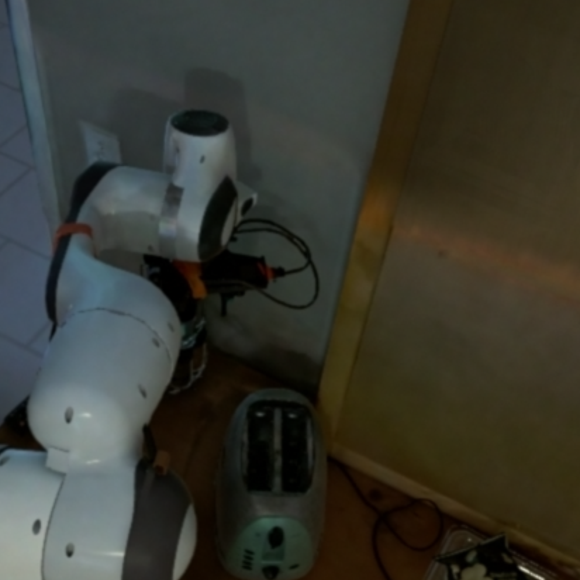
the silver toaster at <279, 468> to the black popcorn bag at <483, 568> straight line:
0.34 meters.
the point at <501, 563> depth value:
1.24 meters.
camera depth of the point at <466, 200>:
1.01 meters.
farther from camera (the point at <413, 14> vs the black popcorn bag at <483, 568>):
The black popcorn bag at <483, 568>.
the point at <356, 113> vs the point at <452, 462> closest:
The point at <356, 113>.
